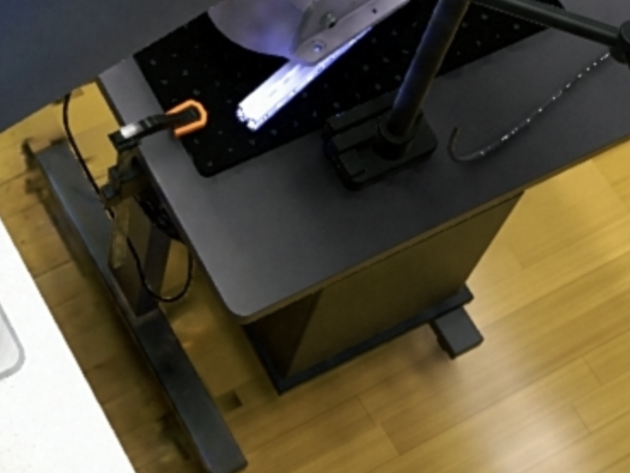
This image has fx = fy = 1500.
So how far away from us is pixel (120, 74) in this picture?
A. 86 cm
B. 157 cm
C. 523 cm
D. 286 cm
=> B
the camera and pixel (482, 245) less than 400 cm apart?
A. Yes
B. No
=> A
Which sits closer to the camera, pixel (501, 371) or pixel (603, 82), in this frame?
A. pixel (501, 371)
B. pixel (603, 82)
=> B
